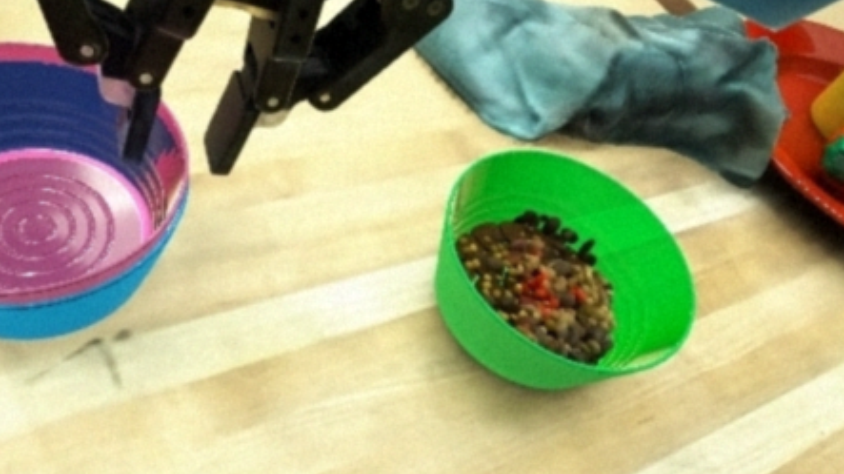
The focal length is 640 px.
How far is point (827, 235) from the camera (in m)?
0.419
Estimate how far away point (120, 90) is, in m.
0.208
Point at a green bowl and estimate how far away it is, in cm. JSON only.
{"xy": [549, 189], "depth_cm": 32.7}
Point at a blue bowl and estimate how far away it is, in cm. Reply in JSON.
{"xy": [69, 313], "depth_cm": 22.2}
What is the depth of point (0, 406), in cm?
23.5
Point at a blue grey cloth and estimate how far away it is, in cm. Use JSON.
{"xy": [496, 71], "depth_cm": 39.5}
